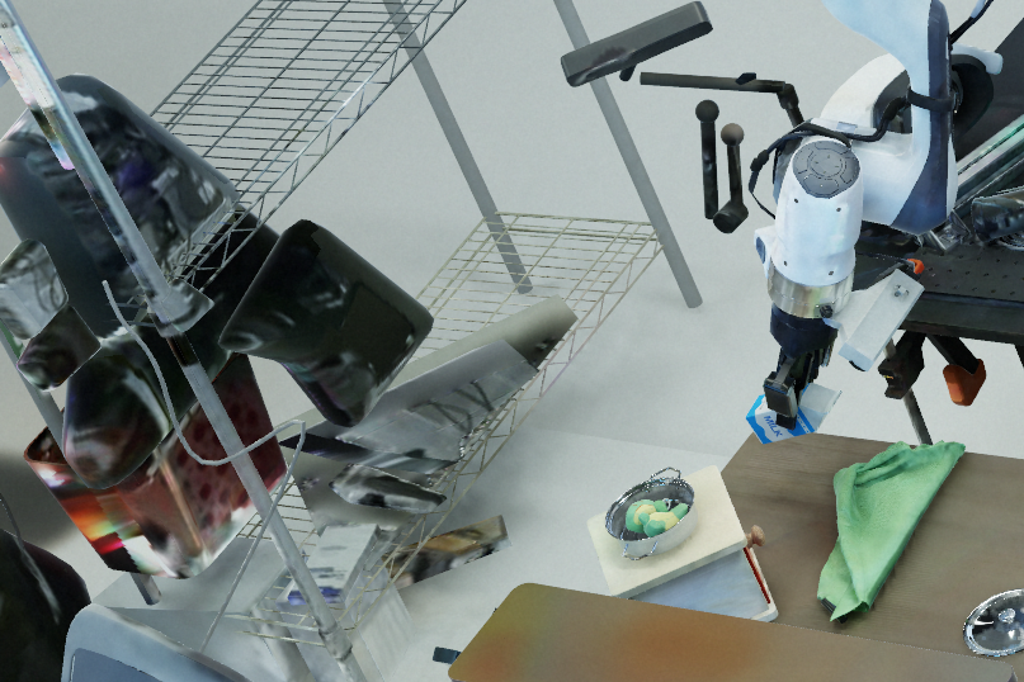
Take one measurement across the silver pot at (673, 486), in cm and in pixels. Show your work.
Real size ≈ 9.6 cm
Opposite edges: (616, 539), (693, 492)
Apparent size = √((693 − 616)² + (539 − 492)²) = 90 px
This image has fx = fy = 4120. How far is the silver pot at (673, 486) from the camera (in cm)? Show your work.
Distance = focal length × real size ÷ apparent size = 4120 × 9.6 ÷ 90 = 439.5 cm
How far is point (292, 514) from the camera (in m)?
6.11
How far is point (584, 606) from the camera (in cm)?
421.8
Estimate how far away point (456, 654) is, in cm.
423.1
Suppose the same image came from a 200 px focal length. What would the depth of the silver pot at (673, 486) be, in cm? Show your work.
Distance = focal length × real size ÷ apparent size = 200 × 9.6 ÷ 90 = 21.3 cm
